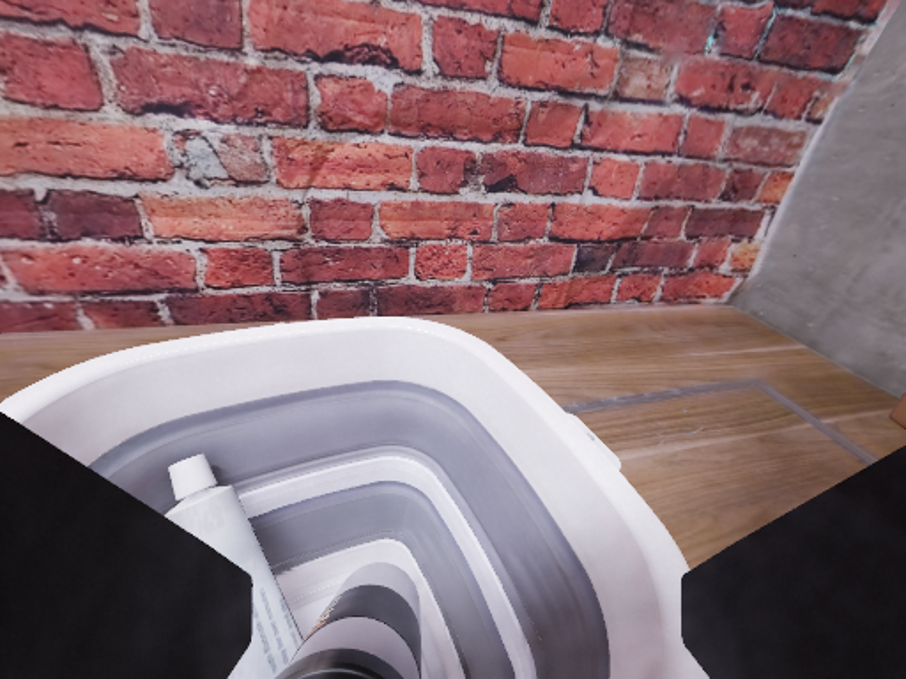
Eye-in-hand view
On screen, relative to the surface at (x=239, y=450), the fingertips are lower.
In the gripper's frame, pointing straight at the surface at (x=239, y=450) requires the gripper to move down.
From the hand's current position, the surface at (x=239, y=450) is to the left.
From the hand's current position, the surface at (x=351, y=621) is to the left.
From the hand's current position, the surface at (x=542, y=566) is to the right.
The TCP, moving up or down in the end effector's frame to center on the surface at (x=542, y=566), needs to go 6.0 cm down.
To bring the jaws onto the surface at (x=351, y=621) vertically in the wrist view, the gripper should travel 7.2 cm down.
